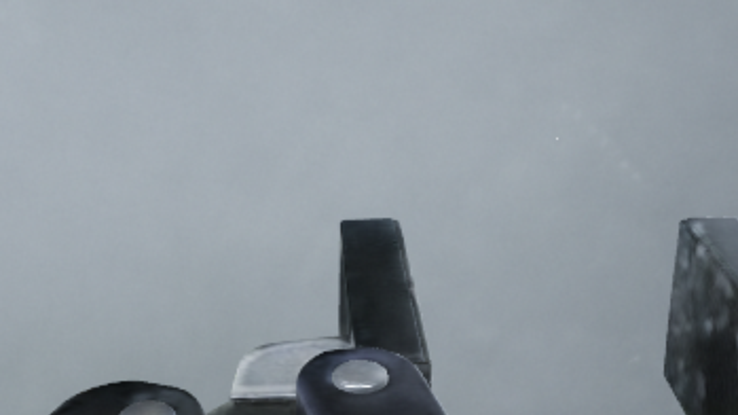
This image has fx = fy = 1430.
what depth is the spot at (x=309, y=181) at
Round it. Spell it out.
Thirty-five centimetres.

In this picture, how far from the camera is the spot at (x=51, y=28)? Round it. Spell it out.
Thirty-four centimetres.

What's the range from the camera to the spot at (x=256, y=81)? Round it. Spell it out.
Thirty-four centimetres.

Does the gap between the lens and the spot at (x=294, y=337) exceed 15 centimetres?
Yes.

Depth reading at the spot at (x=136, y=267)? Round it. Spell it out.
Thirty-five centimetres.

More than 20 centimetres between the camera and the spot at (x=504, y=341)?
Yes.

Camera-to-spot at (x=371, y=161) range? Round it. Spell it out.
Thirty-five centimetres.

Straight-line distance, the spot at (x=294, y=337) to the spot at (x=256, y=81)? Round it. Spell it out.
Six centimetres.

